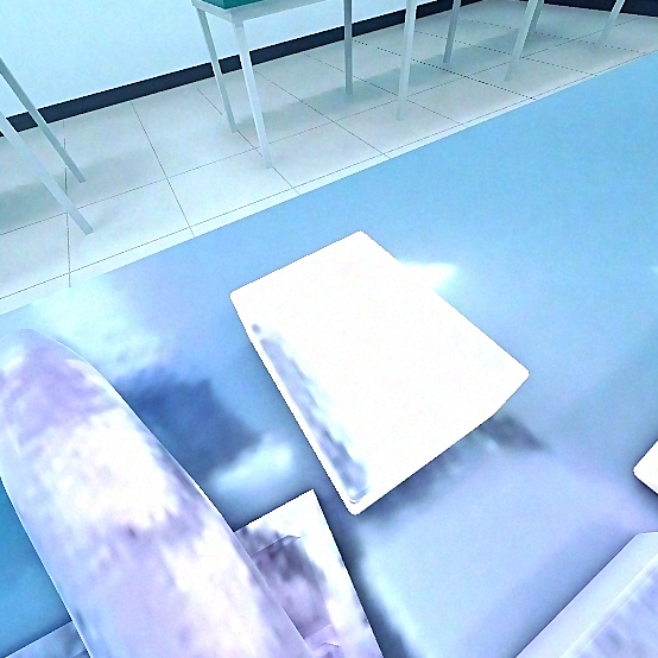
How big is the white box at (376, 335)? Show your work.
Real size ≈ 15.5 cm
Edge pixels: (326, 247), (443, 451)
Apparent size = √((443 - 326)² + (451 - 247)²) = 235 px
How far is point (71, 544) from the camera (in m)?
0.16
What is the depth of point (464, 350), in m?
0.18
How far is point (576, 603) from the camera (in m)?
0.15
